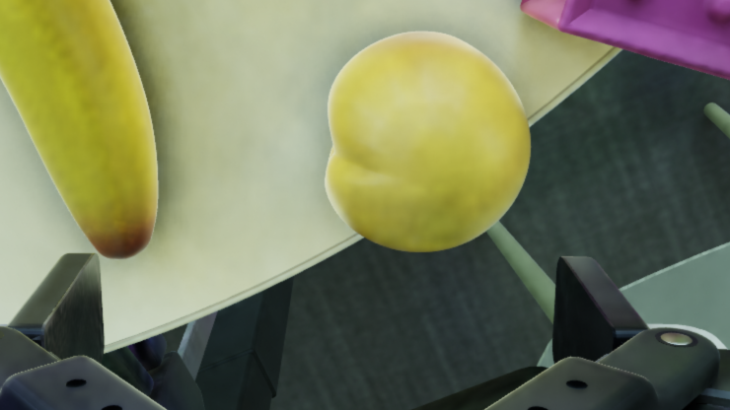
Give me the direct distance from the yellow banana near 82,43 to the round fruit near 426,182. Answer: roughly 10.1 cm
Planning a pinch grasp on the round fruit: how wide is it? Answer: roughly 5.4 cm
